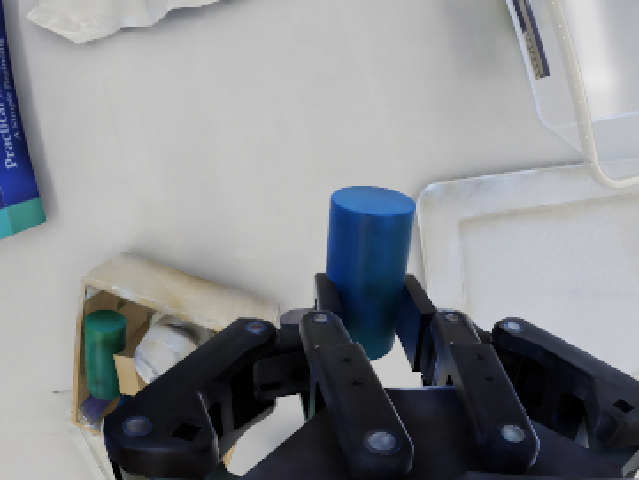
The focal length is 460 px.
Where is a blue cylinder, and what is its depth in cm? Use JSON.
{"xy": [354, 220], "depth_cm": 14.4}
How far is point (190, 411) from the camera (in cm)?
9.0
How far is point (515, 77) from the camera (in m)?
0.265
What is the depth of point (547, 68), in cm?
21.0
